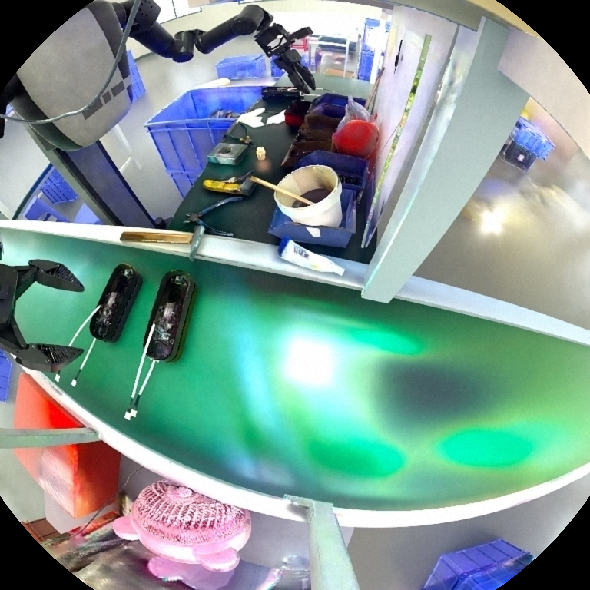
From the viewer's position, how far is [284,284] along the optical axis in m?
0.499

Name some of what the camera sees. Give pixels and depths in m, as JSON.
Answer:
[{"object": "red plastic bag", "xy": [366, 138], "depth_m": 0.499}, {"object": "blue handled pliers", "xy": [193, 218], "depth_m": 0.561}, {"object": "black casing", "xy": [165, 310], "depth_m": 0.429}, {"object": "yellow handled mallet", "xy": [246, 187], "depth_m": 0.576}]

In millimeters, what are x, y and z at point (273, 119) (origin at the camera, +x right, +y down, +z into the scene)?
(-77, -641, 738)

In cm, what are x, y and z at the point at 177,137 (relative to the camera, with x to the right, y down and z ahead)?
(-58.4, -78.7, 95.3)

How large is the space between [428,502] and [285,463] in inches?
12.42

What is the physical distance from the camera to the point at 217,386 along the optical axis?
1.393 ft

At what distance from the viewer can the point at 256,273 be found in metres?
0.509

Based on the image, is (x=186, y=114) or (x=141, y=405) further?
(x=186, y=114)

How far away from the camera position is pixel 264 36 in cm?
45.6

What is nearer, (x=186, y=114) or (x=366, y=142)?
(x=366, y=142)

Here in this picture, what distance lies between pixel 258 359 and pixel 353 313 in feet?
0.670

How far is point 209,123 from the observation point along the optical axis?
855 mm

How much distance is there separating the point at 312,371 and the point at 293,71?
85.5 centimetres

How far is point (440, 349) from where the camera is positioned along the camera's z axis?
44.1cm

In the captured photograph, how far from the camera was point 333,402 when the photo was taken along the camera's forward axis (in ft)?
1.354

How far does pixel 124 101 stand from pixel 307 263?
58.8cm

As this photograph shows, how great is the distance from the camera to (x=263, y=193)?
1.954 feet

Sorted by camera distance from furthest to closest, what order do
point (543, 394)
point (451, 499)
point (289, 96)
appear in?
1. point (289, 96)
2. point (543, 394)
3. point (451, 499)
